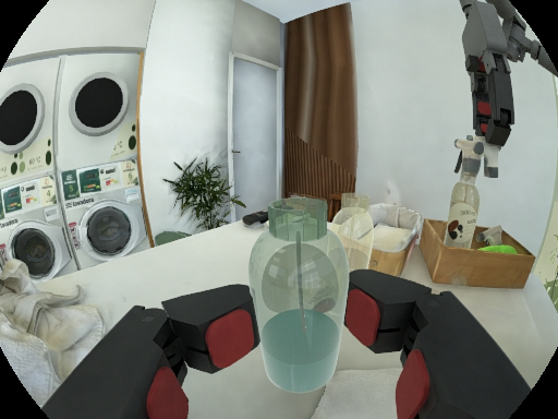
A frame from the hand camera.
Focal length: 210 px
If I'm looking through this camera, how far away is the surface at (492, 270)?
22.5 cm

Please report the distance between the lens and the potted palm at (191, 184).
179.3 cm

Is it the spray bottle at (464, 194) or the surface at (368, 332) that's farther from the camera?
The spray bottle at (464, 194)

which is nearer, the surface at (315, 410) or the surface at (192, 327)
The surface at (192, 327)

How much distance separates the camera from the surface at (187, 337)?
8.9 cm

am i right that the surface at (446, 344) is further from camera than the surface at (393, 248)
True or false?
False

